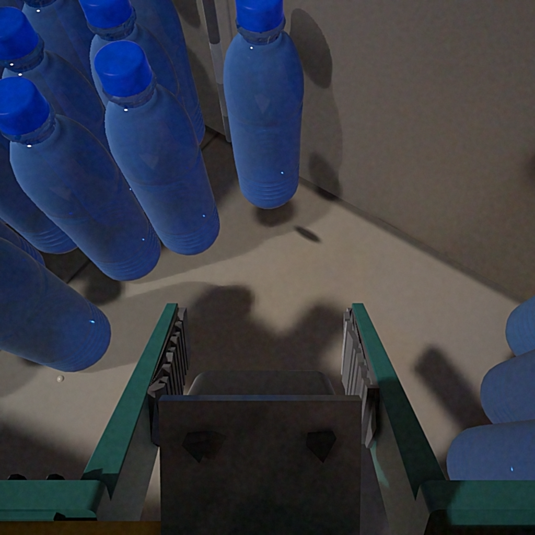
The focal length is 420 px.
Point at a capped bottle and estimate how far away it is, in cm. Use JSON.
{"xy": [260, 78], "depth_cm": 27.1}
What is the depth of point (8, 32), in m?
0.24
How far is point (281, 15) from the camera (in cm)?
25.0
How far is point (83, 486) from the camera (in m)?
0.08
